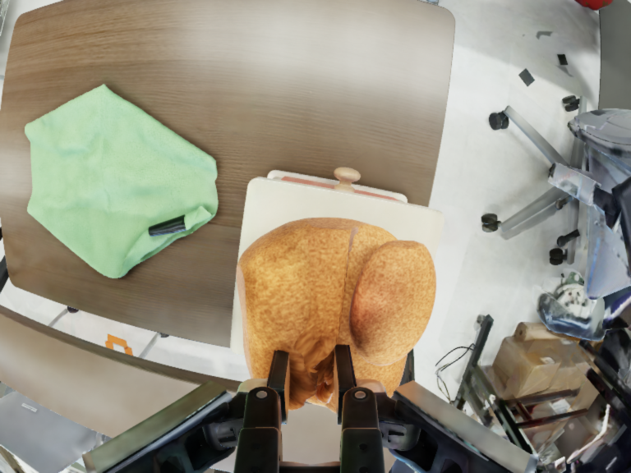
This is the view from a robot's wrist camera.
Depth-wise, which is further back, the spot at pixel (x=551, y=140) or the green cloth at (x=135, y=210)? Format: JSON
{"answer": "spot at pixel (x=551, y=140)"}
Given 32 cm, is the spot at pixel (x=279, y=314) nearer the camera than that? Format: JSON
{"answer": true}
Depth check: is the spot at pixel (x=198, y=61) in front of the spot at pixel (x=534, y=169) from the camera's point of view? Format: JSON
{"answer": true}
